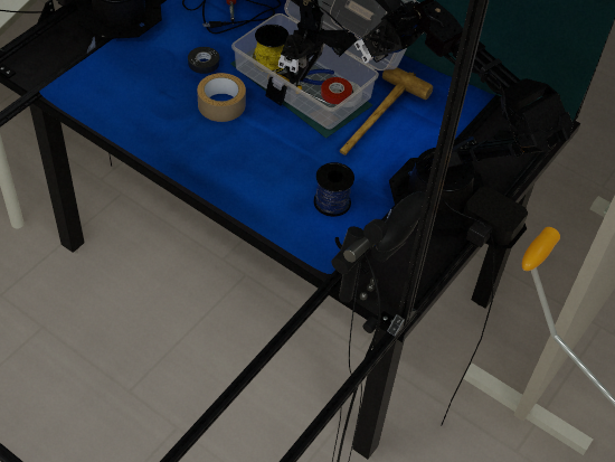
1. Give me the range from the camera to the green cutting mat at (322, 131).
roughly 7.4 ft
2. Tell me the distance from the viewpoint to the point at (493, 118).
roughly 7.6 ft
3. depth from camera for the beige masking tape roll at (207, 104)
roughly 7.3 ft
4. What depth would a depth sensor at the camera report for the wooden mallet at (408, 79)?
roughly 7.6 ft
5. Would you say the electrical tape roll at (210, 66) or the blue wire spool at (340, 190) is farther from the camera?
the electrical tape roll
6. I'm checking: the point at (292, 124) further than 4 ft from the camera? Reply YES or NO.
YES
